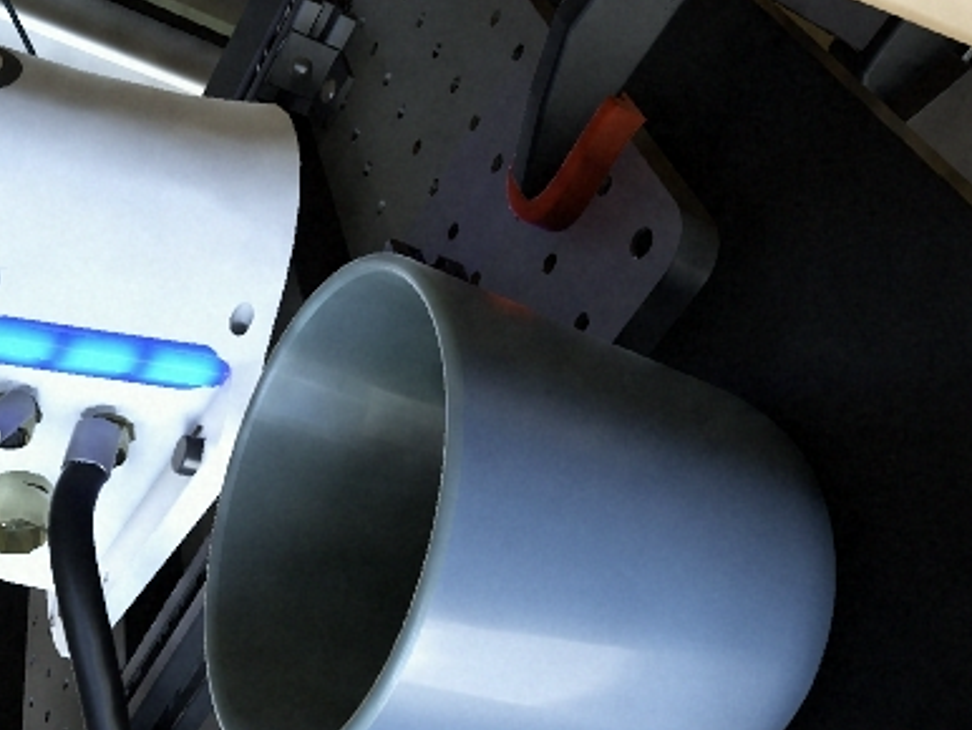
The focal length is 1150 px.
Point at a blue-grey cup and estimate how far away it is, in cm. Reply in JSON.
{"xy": [517, 625], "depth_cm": 16.5}
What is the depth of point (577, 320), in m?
0.280
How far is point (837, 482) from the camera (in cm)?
21.4
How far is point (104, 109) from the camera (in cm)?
36.4
